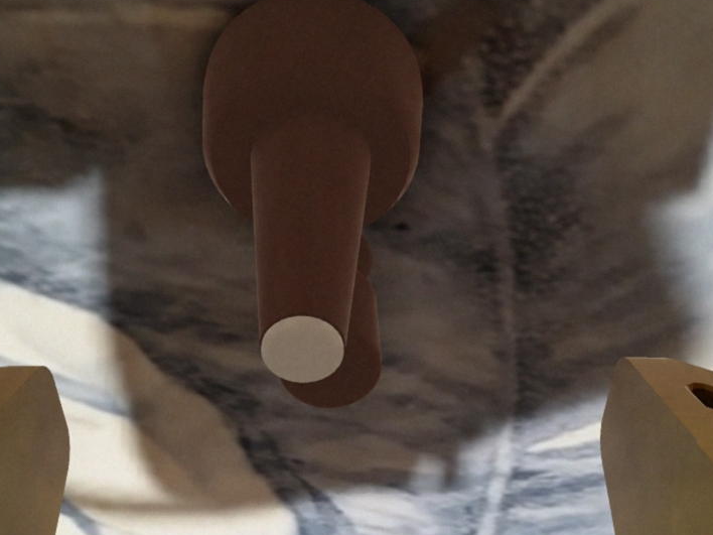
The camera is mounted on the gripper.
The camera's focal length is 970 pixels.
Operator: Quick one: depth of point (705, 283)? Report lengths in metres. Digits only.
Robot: 0.167
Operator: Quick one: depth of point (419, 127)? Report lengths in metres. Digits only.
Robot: 0.132
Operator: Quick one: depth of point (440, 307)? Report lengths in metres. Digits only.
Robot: 0.170
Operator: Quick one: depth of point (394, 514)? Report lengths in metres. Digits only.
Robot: 0.206
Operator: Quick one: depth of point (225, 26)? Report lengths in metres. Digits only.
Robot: 0.137
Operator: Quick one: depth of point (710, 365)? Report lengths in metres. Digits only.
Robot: 0.179
